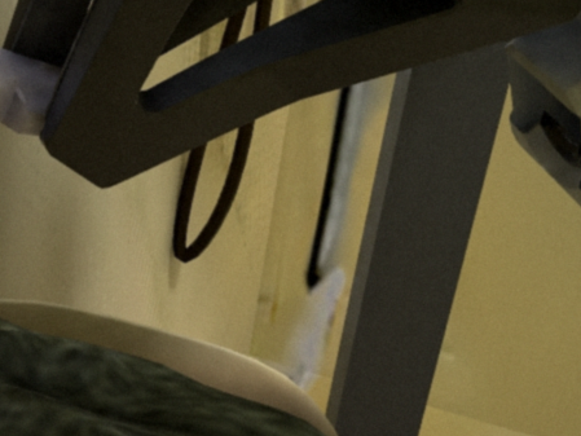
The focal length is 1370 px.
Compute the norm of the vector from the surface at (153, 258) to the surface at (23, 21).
about 0.928 m

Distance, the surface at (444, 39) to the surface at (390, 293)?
about 0.436 m

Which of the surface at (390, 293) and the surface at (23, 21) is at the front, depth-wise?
the surface at (23, 21)

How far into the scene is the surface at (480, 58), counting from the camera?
about 0.576 m

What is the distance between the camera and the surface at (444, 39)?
about 0.209 m

